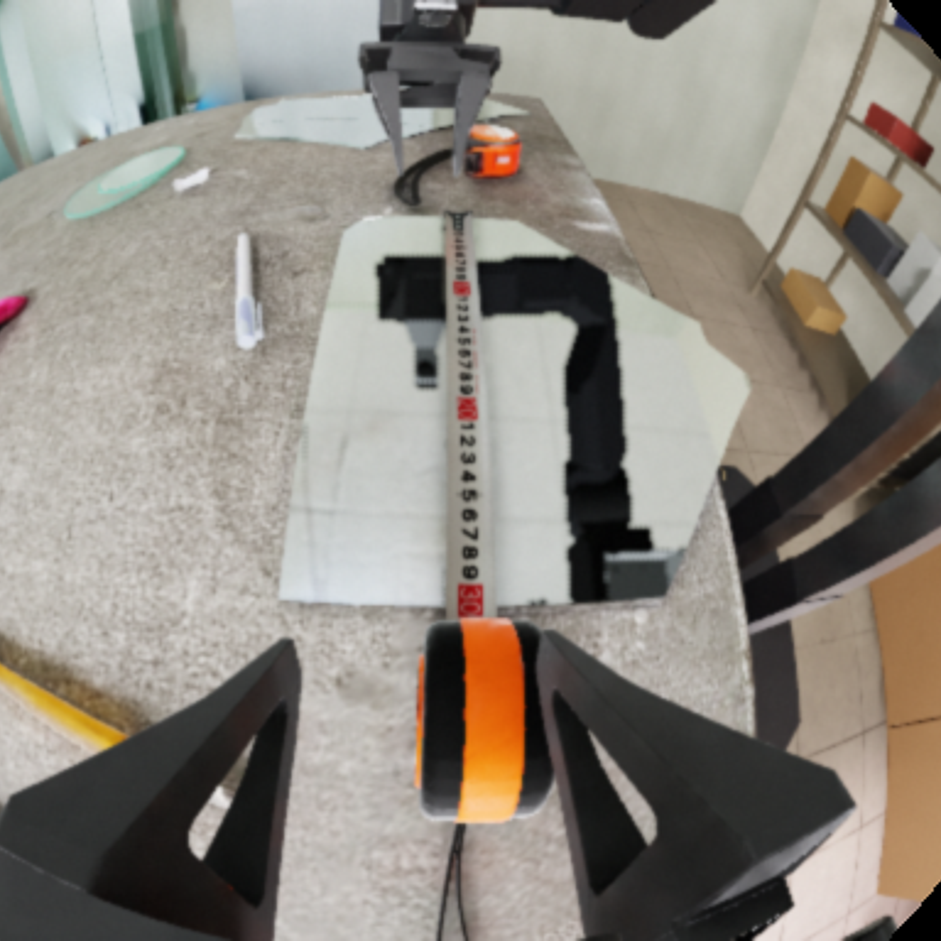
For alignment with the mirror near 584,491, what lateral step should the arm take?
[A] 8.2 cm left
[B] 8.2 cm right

[B] 8.2 cm right

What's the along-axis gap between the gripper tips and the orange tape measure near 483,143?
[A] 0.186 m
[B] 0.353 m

[B] 0.353 m

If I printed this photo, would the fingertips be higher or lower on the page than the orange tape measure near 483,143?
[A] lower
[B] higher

[A] lower

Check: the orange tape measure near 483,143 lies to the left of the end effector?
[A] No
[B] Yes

[A] No

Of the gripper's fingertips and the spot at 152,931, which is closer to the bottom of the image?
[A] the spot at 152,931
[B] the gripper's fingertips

[A] the spot at 152,931

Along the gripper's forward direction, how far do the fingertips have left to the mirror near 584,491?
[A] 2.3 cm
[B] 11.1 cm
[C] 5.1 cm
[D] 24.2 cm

[B] 11.1 cm

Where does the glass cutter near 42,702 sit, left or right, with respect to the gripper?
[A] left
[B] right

[A] left

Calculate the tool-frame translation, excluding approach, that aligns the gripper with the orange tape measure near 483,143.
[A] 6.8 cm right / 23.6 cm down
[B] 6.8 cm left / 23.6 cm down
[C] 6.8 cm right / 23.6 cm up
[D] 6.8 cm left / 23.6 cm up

[C] 6.8 cm right / 23.6 cm up

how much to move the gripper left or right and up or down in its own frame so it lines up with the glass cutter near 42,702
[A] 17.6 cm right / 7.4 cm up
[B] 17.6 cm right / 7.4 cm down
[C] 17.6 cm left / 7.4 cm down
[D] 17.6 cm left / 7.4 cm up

[C] 17.6 cm left / 7.4 cm down

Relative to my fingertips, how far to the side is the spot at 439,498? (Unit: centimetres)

1.2 cm right

